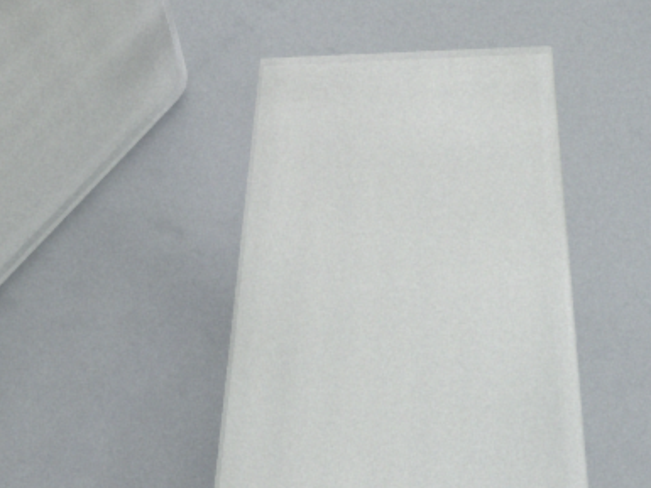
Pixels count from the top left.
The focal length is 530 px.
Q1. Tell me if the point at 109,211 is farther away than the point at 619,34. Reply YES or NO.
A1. NO

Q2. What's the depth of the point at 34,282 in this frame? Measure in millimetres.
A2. 166 mm

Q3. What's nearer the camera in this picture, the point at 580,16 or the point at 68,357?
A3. The point at 68,357

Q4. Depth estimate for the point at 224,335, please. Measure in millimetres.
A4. 159 mm

